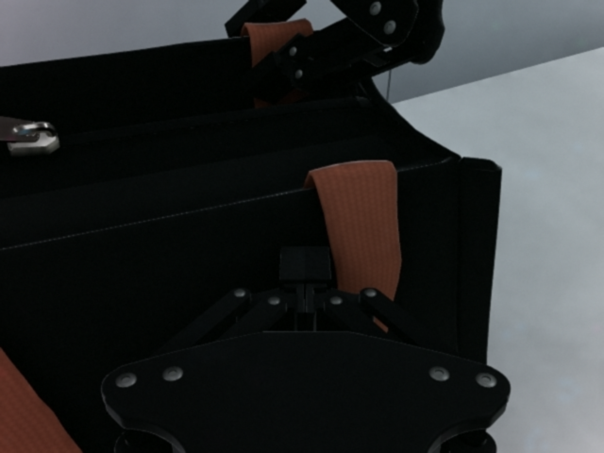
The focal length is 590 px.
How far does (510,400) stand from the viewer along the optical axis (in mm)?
304

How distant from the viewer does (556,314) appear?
349mm

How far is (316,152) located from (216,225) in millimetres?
52

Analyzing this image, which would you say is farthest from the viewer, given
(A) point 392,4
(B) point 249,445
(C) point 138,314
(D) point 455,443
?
(A) point 392,4

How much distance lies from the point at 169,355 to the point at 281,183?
3.24 inches

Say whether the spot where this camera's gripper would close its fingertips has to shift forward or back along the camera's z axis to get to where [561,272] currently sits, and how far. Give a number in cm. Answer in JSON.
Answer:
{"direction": "forward", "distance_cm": 18.0}

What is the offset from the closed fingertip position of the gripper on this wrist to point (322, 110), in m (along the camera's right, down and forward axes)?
(0.007, -0.054, 0.019)

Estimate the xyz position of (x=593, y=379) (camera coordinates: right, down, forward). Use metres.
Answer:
(0.156, 0.082, 0.314)

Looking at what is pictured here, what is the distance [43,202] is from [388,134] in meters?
0.120

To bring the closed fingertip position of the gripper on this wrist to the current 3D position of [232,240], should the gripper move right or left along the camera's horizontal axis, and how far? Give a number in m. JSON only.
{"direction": "left", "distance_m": 0.022}

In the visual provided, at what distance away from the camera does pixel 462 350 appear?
0.813 ft

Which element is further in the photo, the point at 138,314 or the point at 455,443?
the point at 138,314

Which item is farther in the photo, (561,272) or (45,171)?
(561,272)

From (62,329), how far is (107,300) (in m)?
0.014

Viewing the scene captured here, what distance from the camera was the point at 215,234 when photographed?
0.587ft

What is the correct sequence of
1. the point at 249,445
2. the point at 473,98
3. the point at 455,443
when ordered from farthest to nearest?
1. the point at 473,98
2. the point at 455,443
3. the point at 249,445

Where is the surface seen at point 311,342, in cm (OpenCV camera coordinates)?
(0.2, 2.8, 14.2)

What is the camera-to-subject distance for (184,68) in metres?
0.243

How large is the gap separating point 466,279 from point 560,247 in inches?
7.82

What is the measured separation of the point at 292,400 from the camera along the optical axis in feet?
0.410

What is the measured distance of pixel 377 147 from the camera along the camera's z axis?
0.214 m

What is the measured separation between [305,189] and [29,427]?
10.7 cm

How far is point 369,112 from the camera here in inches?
8.75

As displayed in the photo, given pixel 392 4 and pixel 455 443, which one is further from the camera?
pixel 392 4

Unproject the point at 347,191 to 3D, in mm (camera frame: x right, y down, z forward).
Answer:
(15, -11, 186)

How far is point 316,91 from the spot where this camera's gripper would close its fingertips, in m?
0.076

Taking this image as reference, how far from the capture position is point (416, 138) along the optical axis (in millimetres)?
212
